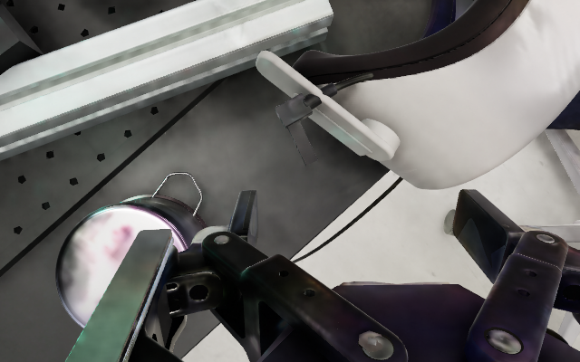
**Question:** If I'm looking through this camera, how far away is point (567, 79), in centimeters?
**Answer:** 19.5 cm.

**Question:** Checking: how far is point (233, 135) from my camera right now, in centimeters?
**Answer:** 28.2 cm.

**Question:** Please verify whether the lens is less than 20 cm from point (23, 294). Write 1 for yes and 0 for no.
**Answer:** 0

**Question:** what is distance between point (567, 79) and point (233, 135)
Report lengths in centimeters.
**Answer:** 21.1 cm.

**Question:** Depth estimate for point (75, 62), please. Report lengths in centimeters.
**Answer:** 22.7 cm.

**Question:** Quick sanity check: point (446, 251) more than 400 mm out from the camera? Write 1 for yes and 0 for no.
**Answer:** 1

